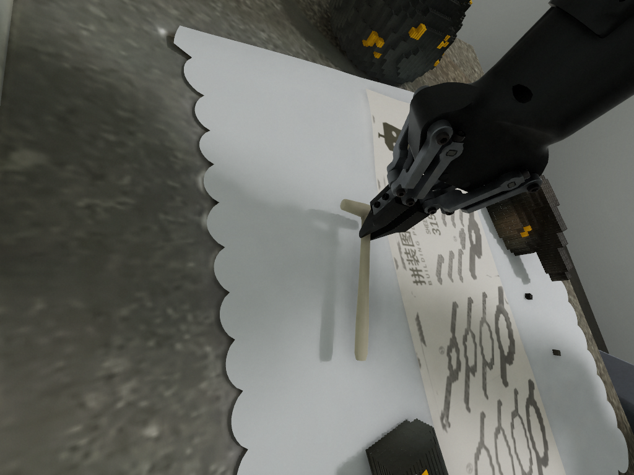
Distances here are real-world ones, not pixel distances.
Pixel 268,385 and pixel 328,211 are 16 cm apart.
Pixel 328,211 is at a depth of 24 cm.
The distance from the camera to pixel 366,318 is 19 cm.
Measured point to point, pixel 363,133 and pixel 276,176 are 14 cm apart.
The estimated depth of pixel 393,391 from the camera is 22 cm.
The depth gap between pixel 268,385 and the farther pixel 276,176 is 5 cm.
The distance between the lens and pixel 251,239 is 20 cm.
